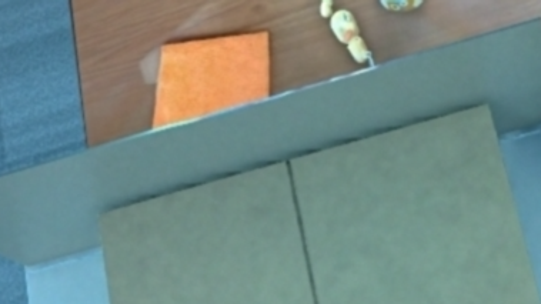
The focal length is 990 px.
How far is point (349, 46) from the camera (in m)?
1.218
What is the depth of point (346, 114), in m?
1.130
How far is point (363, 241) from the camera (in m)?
1.151
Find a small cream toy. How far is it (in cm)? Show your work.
Location: (357, 49)
Endpoints: (336, 11), (362, 62)
Size in the image = √((362 − 336)² + (62 − 11)²) = 57 px
Physical size ≈ 7.2 cm
Depth = focal length × physical size / size in the image = 990 × 7.2 / 57 = 125.1 cm
